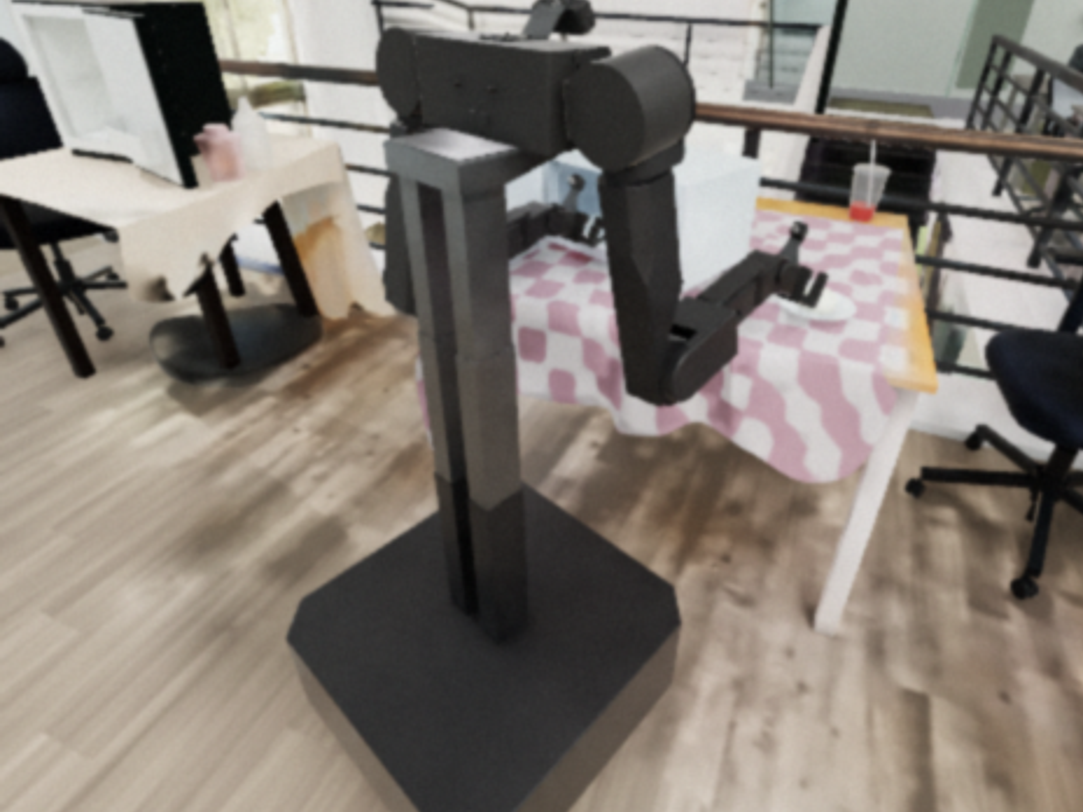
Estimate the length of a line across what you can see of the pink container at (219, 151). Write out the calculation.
Physical size: about 16.8 cm
Edge pixels: (216, 124), (223, 181)
Size in the image = sqrt((223 - 216)^2 + (181 - 124)^2) = 57 px
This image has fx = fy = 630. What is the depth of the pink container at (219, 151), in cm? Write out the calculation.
Depth = focal length * physical size / size in the image = 630 * 16.8 / 57 = 185.7 cm
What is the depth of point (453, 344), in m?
0.965
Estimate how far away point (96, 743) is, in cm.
126.3
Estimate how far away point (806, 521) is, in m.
1.841
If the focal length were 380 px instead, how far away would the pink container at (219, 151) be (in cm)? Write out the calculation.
Depth = focal length * physical size / size in the image = 380 * 16.8 / 57 = 112.0 cm
